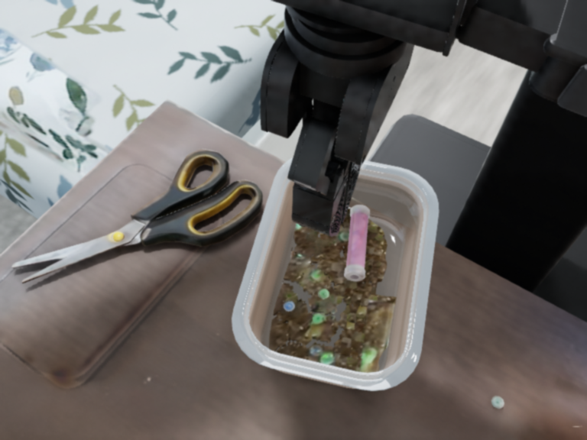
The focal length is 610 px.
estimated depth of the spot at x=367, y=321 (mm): 403
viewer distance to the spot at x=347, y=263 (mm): 415
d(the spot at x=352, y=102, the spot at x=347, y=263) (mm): 174
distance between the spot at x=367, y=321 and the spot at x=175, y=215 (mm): 158
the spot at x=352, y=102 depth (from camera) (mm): 261
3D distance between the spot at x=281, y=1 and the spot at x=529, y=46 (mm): 100
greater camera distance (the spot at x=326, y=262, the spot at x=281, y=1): spot at x=326, y=262
